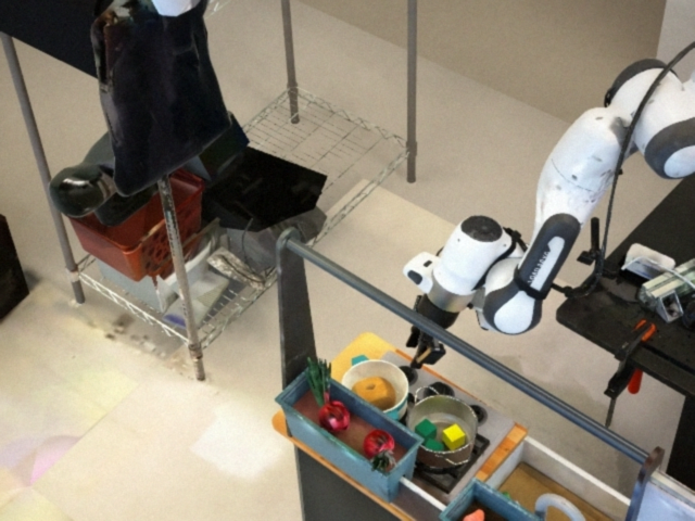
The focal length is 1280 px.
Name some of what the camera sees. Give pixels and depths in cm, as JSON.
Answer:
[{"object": "red vegetable", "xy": [380, 449], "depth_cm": 219.0}, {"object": "yellow cube", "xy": [453, 439], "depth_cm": 231.5}]

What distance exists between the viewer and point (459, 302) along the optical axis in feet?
7.450

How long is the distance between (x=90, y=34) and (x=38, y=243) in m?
1.273

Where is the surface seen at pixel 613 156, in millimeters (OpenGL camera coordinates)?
(417, 163, -2013)

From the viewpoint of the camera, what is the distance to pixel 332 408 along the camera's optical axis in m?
2.241

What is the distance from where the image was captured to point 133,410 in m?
3.178

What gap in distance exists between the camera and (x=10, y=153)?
12.578 ft

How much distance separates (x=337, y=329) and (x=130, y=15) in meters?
1.207

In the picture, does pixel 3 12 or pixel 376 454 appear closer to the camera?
pixel 376 454

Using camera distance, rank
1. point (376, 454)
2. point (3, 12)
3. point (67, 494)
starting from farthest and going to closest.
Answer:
1. point (67, 494)
2. point (3, 12)
3. point (376, 454)

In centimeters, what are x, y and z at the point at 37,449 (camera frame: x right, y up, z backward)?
(-75.2, -45.9, -310.9)

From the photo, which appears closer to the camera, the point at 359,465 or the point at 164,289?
the point at 359,465

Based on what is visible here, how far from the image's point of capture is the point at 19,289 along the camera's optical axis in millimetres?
3404

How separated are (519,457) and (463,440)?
166 millimetres

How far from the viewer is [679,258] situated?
2.485m

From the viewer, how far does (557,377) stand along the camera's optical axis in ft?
10.512

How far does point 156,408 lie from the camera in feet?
10.433

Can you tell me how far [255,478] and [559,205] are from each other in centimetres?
126.7
